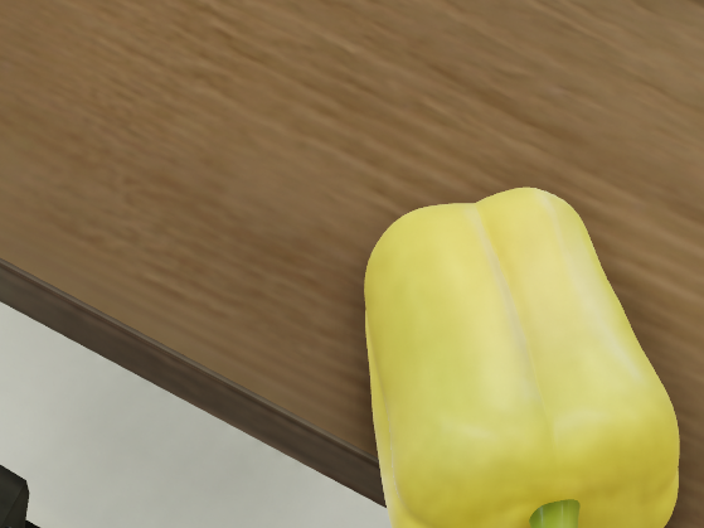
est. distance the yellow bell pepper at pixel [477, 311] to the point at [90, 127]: 10 centimetres
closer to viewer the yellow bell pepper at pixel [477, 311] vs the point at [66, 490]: the yellow bell pepper at pixel [477, 311]
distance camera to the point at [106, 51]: 60 centimetres
